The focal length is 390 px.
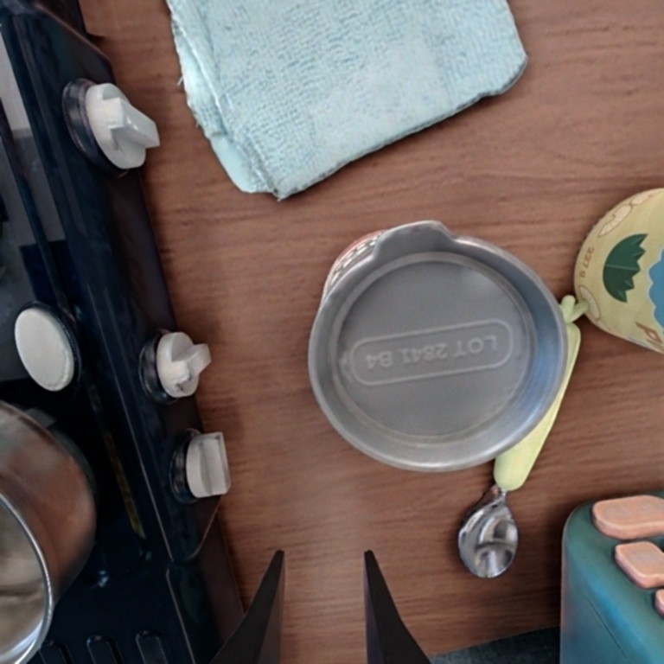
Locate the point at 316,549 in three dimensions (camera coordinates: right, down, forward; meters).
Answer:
(-0.009, 0.121, 0.219)

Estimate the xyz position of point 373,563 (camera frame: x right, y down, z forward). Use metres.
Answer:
(0.013, 0.071, 0.121)

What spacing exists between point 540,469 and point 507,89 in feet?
0.589

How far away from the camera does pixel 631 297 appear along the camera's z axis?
0.143 meters

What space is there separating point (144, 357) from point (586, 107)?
203 millimetres

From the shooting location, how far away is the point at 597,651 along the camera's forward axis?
6.46 inches

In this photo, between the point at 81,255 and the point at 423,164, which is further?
the point at 423,164

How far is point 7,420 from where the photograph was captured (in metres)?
0.123

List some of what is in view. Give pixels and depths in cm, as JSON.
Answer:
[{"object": "tomato sauce can", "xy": [414, 305], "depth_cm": 10.5}]

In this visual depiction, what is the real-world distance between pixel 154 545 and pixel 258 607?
8.3 cm

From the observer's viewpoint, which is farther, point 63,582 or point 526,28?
point 526,28

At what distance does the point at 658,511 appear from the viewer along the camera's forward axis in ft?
0.602

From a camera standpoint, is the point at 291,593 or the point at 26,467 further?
the point at 291,593

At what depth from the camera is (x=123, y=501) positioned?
156mm

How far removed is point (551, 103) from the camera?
16.0cm

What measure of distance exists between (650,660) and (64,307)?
234 millimetres

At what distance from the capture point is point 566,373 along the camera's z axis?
0.174m

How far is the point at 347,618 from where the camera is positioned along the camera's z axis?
23.1 cm
